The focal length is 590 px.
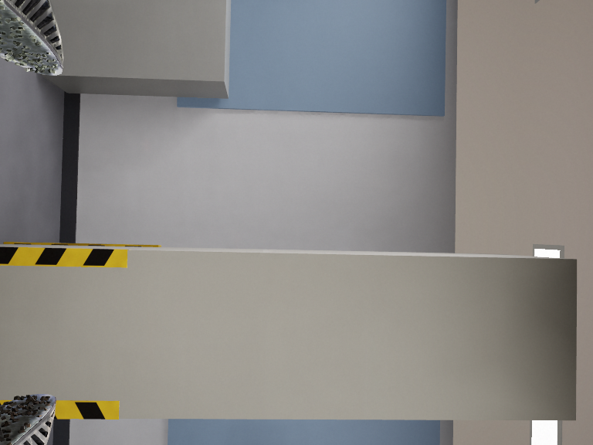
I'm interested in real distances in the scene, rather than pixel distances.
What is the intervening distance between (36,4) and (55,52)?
0.049 ft

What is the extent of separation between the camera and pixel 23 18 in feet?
0.465

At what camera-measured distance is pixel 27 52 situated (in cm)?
15.9

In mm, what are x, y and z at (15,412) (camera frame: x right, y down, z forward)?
(-76, 51, 159)

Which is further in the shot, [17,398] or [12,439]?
[17,398]

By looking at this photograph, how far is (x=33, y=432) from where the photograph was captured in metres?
0.152

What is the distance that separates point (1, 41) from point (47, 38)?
11mm

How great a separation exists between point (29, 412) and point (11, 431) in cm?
1.0

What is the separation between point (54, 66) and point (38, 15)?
18mm

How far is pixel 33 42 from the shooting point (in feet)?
0.505

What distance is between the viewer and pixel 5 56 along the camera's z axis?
162mm

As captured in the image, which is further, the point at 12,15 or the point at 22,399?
the point at 22,399

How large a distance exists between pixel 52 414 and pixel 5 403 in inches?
0.51

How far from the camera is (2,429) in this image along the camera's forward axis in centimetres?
15.0

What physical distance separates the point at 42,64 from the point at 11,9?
31 millimetres

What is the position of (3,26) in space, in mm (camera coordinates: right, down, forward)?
(-72, -48, 145)

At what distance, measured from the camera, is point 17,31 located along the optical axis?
0.147 metres

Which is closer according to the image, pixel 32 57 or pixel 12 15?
pixel 12 15

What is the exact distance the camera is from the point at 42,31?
152 mm

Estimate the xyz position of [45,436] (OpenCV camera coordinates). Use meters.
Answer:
(-0.068, 0.058, 0.160)

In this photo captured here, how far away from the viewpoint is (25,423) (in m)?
0.152
